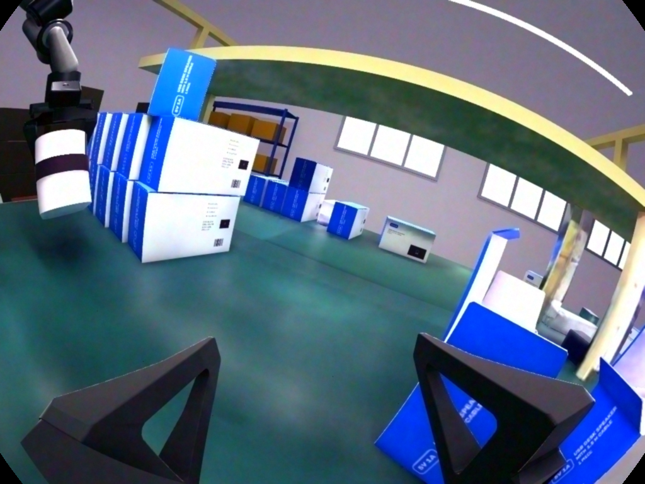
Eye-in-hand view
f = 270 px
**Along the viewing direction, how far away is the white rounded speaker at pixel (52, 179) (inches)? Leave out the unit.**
7.2

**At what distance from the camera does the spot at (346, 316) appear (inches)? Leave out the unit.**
15.0

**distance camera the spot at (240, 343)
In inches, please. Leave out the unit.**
10.1

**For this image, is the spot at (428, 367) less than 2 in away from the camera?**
No.

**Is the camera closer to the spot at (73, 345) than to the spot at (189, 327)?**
Yes.

